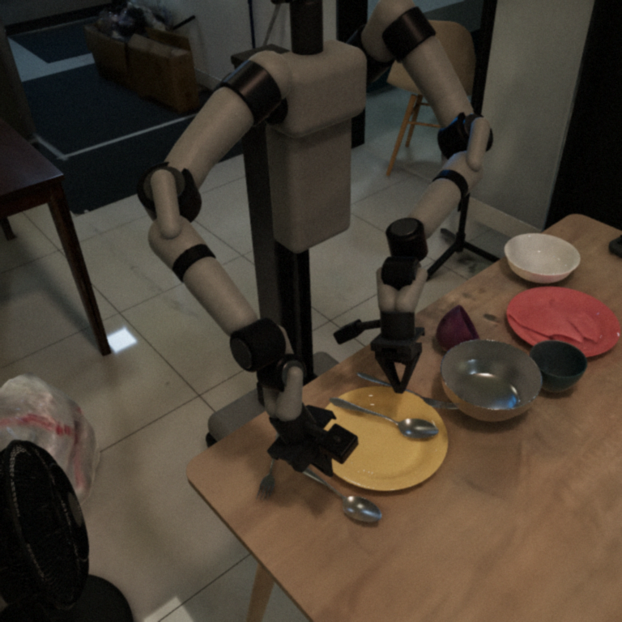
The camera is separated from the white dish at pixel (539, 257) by 1.53 m.
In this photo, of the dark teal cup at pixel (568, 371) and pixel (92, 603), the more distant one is pixel (92, 603).
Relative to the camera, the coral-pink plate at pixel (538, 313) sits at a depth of 1.38 m.
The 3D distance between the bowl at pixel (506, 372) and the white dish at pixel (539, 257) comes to 0.43 m.
